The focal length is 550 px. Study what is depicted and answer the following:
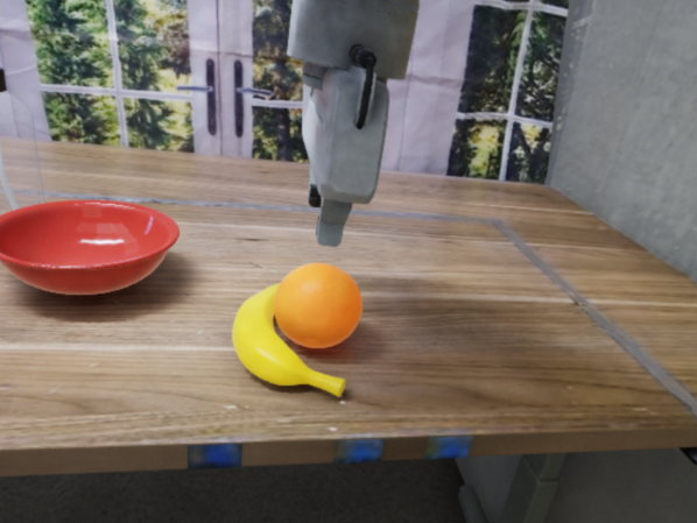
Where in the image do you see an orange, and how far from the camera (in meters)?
(305, 304), 0.453 meters

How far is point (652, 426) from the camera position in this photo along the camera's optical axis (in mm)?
441

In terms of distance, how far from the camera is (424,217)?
0.855 metres

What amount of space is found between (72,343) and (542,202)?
2.729 ft

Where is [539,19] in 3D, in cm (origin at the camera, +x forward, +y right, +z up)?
(103.5, 36.1, 45.7)

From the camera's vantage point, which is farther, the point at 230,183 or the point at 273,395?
the point at 230,183

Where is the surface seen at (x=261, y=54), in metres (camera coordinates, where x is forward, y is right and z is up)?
(0.971, -0.148, 0.356)

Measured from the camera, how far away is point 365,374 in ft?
1.524

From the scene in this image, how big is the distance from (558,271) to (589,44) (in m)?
0.578

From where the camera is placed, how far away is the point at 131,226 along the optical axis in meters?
0.602

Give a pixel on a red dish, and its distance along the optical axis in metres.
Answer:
[105,228], 0.601 metres

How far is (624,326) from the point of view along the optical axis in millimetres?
599

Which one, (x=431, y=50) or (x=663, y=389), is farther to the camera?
(x=431, y=50)

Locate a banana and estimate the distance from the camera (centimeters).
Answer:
(277, 364), 42.3 centimeters

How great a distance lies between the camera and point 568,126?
3.629ft

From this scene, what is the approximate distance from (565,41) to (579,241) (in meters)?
0.527

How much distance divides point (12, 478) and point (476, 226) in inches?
50.14

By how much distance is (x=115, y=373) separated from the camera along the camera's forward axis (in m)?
0.432

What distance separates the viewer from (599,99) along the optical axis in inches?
39.71

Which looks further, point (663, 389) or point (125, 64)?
point (125, 64)
